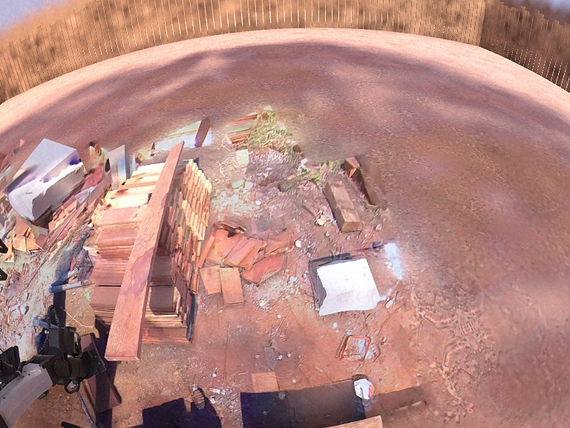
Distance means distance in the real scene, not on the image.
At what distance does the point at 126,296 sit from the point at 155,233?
0.193 metres

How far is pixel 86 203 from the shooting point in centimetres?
119.4

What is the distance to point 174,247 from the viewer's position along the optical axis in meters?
0.786

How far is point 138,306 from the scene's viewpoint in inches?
18.82

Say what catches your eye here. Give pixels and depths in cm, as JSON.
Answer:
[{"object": "long plank", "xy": [133, 306], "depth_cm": 47.8}, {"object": "grey-white block", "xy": [48, 162], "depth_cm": 121.1}, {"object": "orange wood offcut", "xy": [224, 244], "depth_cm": 98.8}, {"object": "white stone", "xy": [361, 389], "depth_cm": 61.5}]

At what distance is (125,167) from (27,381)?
4.003ft

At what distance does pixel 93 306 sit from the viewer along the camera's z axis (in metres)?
0.641

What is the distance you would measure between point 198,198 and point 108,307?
0.567m

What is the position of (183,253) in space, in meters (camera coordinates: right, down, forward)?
(-0.317, 0.122, 0.853)

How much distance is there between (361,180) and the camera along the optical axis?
4.146 ft

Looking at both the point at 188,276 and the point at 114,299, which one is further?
the point at 188,276

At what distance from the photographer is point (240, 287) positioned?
0.872m

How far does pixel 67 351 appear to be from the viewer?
492 millimetres

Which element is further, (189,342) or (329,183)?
(329,183)

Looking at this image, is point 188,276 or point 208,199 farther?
point 208,199

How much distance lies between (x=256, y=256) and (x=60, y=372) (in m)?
0.681

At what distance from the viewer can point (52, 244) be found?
3.284 feet

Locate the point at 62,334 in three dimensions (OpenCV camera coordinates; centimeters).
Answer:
(-53.3, 28.9, 49.9)
